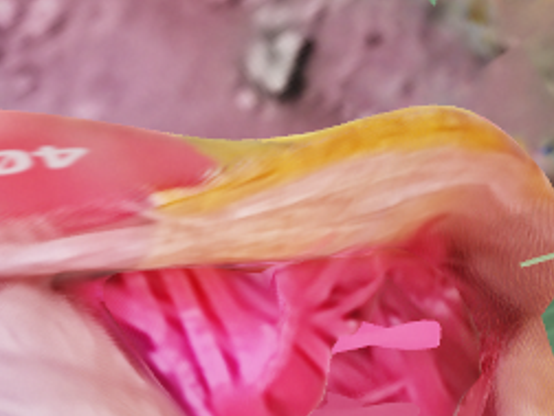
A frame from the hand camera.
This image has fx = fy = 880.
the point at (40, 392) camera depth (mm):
276
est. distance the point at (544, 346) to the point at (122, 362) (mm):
195
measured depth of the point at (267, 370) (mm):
385
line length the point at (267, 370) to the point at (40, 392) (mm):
129
